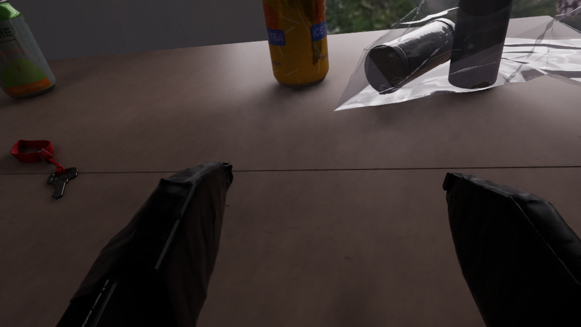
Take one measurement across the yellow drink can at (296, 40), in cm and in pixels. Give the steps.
Real size ≈ 6.4 cm
Edges: (268, 42), (327, 38)
Apparent size = sqrt((327 - 268)^2 + (42 - 38)^2) = 59 px
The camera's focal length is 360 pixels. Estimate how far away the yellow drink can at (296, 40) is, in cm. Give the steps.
Distance = focal length * real size / apparent size = 360 * 6.4 / 59 = 39.1 cm
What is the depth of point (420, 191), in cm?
24.0
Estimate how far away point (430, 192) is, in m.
0.24
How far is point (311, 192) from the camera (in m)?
0.25
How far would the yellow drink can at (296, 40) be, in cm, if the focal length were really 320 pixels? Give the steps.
Distance = focal length * real size / apparent size = 320 * 6.4 / 59 = 34.7 cm
